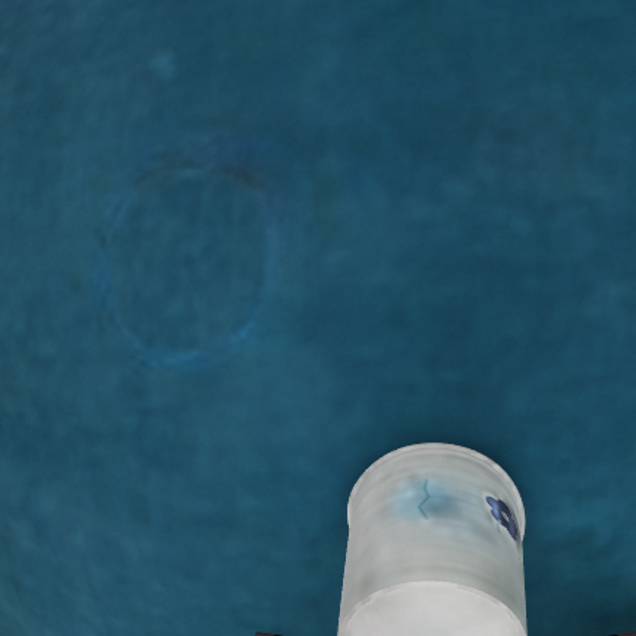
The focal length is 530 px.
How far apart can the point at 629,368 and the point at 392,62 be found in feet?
0.51

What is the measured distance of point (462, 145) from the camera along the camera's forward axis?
18.9cm

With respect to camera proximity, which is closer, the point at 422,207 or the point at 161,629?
the point at 422,207

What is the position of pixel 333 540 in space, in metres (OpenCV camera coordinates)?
(0.003, 0.095, 0.217)

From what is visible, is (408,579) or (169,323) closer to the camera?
(408,579)

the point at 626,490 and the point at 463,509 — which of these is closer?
the point at 463,509

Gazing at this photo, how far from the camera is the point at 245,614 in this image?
0.23 m

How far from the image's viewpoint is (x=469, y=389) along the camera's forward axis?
0.646ft

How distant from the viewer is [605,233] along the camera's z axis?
178mm

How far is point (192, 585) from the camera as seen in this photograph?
238mm

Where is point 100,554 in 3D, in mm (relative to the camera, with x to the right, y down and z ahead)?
(-120, 123, 250)

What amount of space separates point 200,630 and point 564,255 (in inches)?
9.82

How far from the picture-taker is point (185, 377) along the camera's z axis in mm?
225

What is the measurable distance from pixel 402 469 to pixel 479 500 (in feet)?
0.11

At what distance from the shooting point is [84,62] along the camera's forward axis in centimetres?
22.6

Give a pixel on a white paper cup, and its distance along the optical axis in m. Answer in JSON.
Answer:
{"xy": [427, 563], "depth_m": 0.129}

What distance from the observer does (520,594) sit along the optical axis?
13.1cm

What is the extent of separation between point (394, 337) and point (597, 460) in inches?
3.79
